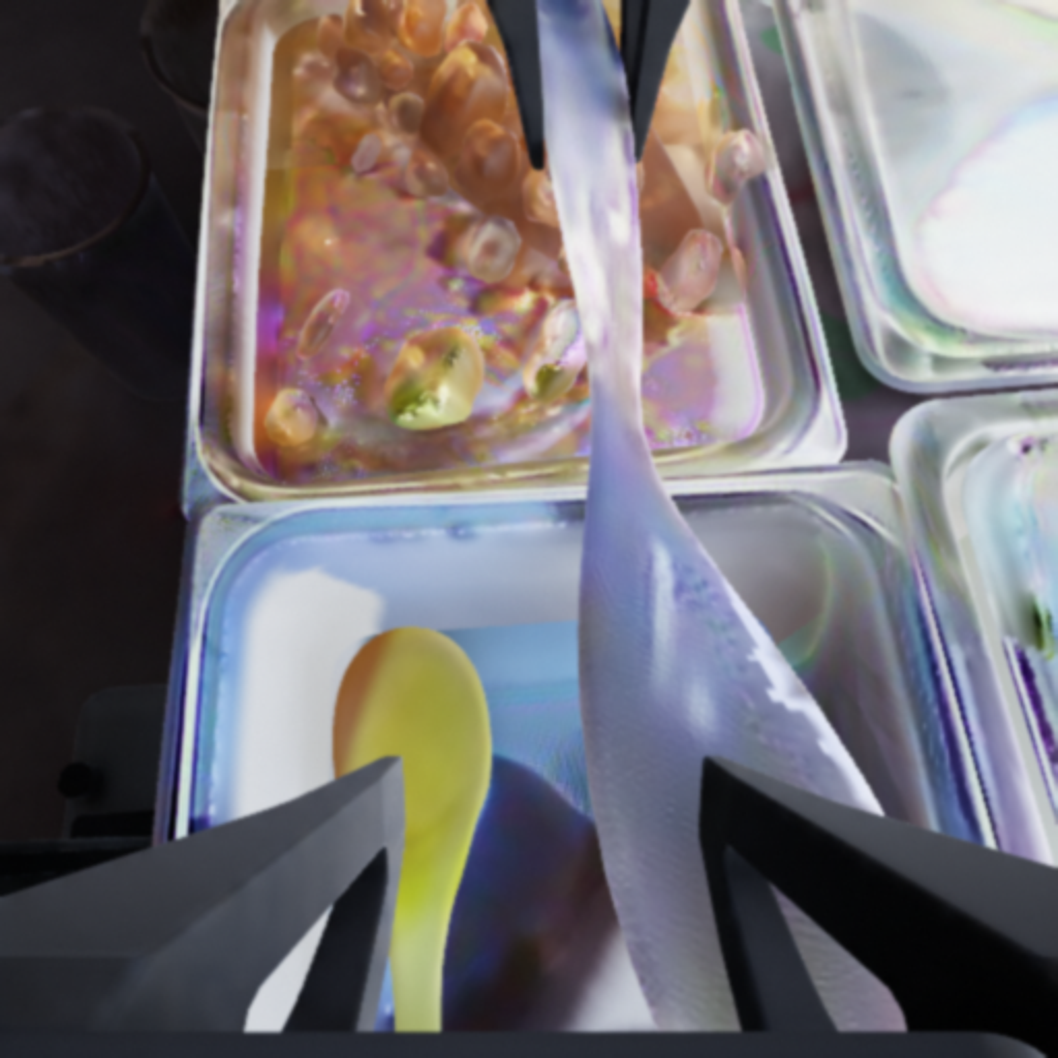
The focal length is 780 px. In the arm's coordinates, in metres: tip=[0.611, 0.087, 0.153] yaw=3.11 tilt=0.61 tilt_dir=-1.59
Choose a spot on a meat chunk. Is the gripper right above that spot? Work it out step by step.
Meat chunk: at (484, 149)
Spot straight below the gripper: (545, 811)
Offset right in the picture ≈ -0.025 m
Offset up in the picture ≈ 0.279 m
Picture right, in the arm's axes = (cos(yaw), sin(yaw)) = (cos(3.11), sin(3.11)) = (-1.000, 0.032)
Picture up, in the arm's axes = (-sin(yaw), cos(yaw)) = (-0.032, -1.000)
Move = offset right * picture right + offset up * picture up = -0.025 * (-1.000, 0.032) + 0.279 * (-0.032, -1.000) = (0.016, -0.280) m
New position = tip + move = (0.611, 0.087) + (0.016, -0.280) = (0.627, -0.193) m
Distance to move = sqrt(0.016^2 + (-0.280)^2) = 0.280 m
Lined up (within 0.02 m)? 0.280 >= 0.02, so no
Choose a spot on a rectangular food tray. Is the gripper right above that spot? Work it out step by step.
Rectangular food tray: at (831, 193)
Spot straight below the gripper: (545, 811)
Offset right in the picture ≈ 0.126 m
Offset up in the picture ≈ 0.249 m
Picture right, in the arm's axes = (cos(yaw), sin(yaw)) = (cos(3.11), sin(3.11)) = (-1.000, 0.032)
Picture up, in the arm's axes = (-sin(yaw), cos(yaw)) = (-0.032, -1.000)
Move = offset right * picture right + offset up * picture up = 0.126 * (-1.000, 0.032) + 0.249 * (-0.032, -1.000) = (-0.134, -0.245) m
New position = tip + move = (0.611, 0.087) + (-0.134, -0.245) = (0.477, -0.158) m
Distance to move = sqrt((-0.134)^2 + (-0.245)^2) = 0.279 m
Lined up (within 0.02 m)? 0.279 >= 0.02, so no
